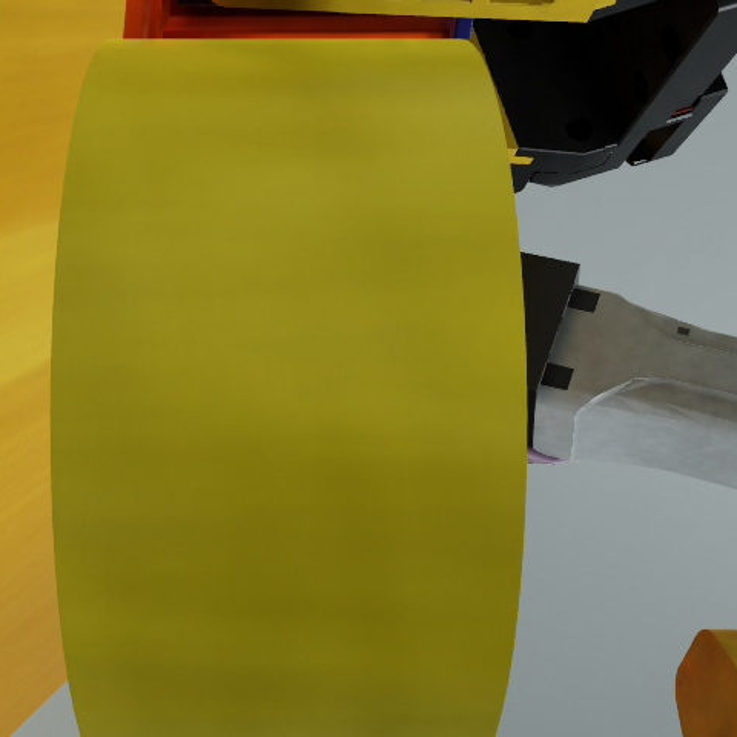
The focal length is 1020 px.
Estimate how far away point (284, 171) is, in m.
0.103
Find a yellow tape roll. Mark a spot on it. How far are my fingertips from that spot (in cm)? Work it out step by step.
Where the fingertips would meet: at (297, 650), depth: about 12.1 cm
Yellow tape roll: at (321, 399), depth: about 9.6 cm
Ahead = object depth - fingertip depth = 9.6 - 12.1 = -2.5 cm
Right of the fingertips: about 0.2 cm
Down from the fingertips: about -3.0 cm
Distance = sqrt(ahead^2 + right^2 + down^2) = sqrt((-2.5)^2 + 0.2^2 + (-3.0)^2) = 3.9 cm
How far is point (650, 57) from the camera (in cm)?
18.8
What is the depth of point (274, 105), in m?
0.109
